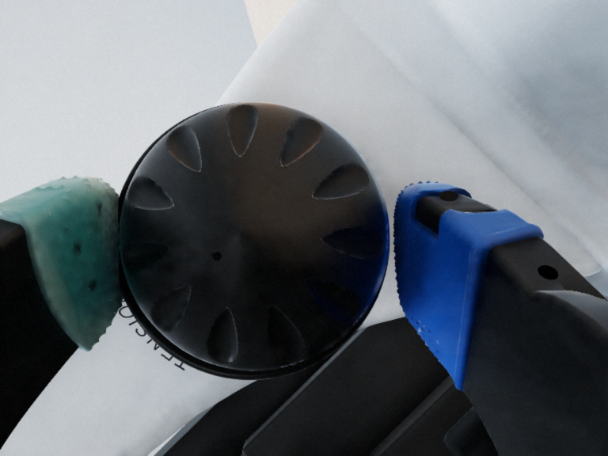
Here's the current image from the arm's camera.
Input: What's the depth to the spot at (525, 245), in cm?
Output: ~8.8 centimetres.
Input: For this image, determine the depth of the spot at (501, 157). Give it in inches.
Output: ~6.4 inches.
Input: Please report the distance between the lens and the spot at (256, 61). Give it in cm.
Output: ~16.6 centimetres.
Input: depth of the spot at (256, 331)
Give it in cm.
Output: ~9.8 centimetres.
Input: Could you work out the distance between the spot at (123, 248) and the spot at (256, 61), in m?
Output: ~0.079 metres.
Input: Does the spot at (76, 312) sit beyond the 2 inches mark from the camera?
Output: Yes.
